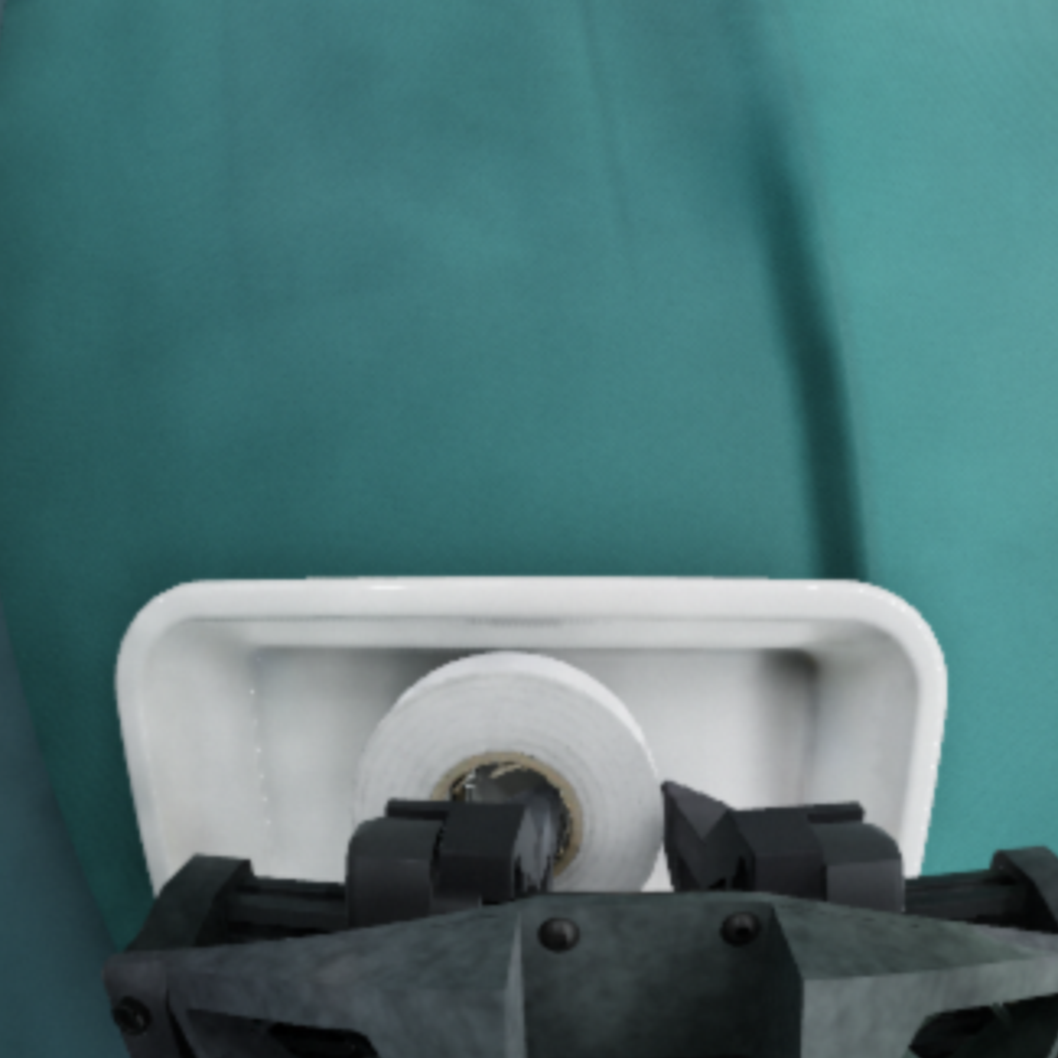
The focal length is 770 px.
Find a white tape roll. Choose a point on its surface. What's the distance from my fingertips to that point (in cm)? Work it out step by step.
Where the fingertips would meet: at (609, 804), depth ≈ 19.5 cm
White tape roll: at (515, 711), depth ≈ 17.4 cm
Forward = object depth − fingertip depth = 17.4 − 19.5 = -2.1 cm
Right of the fingertips ≈ -2.2 cm
Down from the fingertips ≈ -2.6 cm
Straight-line distance = √(forward² + right² + down²) = √((-2.1)² + (-2.2)² + (-2.6)²) = 4.0 cm
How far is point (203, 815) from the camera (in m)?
0.207
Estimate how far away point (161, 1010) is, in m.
0.084
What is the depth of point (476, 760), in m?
0.176
